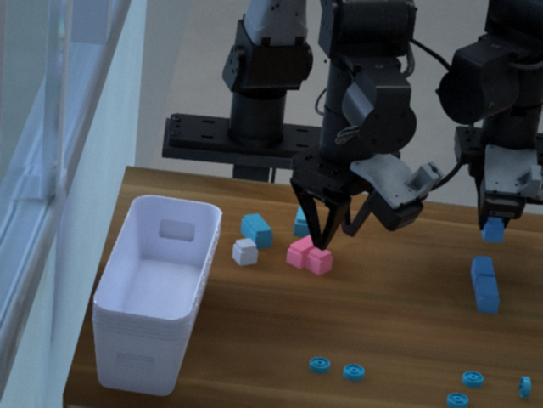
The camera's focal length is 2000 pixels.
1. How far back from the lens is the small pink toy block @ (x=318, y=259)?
2.08 m
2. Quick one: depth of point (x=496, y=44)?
1.98 m
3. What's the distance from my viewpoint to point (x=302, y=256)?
2.08 m
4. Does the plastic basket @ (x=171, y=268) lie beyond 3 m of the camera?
no
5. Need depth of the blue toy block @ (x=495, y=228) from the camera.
2.10 m
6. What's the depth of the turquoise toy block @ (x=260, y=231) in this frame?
2.11 m
